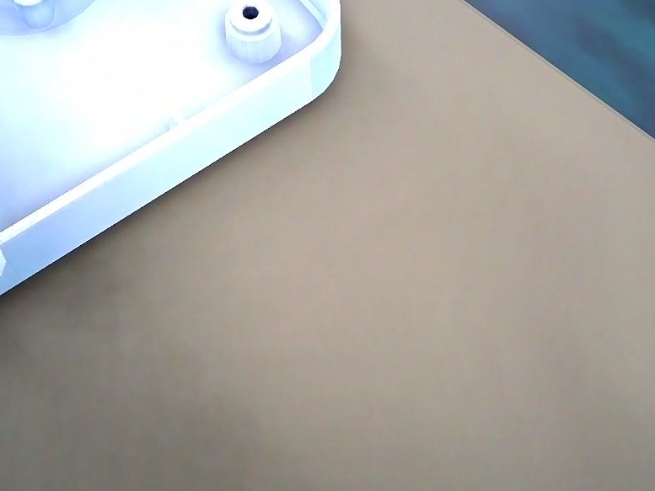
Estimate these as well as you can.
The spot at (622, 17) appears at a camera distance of 179 mm.
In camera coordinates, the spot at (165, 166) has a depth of 152 mm.
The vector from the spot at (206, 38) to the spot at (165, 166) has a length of 28 mm.
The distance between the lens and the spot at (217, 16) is 170 mm.
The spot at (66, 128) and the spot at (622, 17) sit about 99 mm from each other.
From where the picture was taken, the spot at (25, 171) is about 157 mm away.
